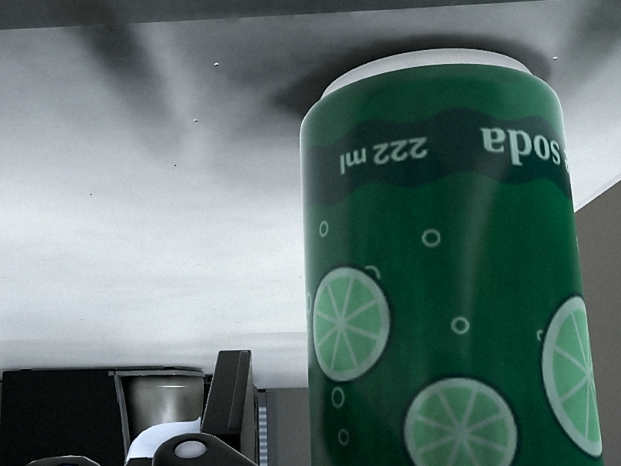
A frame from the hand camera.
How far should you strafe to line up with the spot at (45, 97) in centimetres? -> Maybe 9 cm to the left.
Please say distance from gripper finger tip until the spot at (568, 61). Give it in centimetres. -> 7 cm in a straight line.
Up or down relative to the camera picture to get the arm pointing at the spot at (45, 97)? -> Needs to go up.
